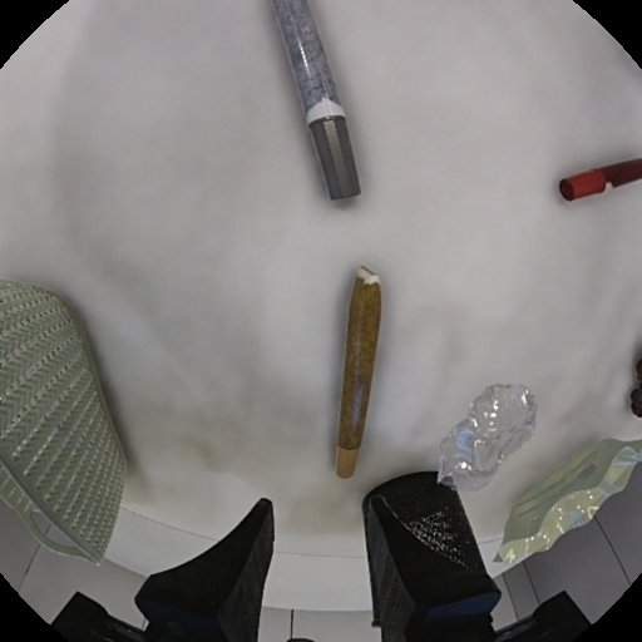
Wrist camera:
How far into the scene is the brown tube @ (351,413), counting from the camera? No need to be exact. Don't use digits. five inches
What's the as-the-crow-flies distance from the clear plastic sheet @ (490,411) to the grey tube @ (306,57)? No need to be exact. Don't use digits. seven inches
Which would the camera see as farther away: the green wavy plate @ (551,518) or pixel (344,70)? the green wavy plate @ (551,518)
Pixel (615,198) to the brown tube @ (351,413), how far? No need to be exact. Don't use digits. nine inches
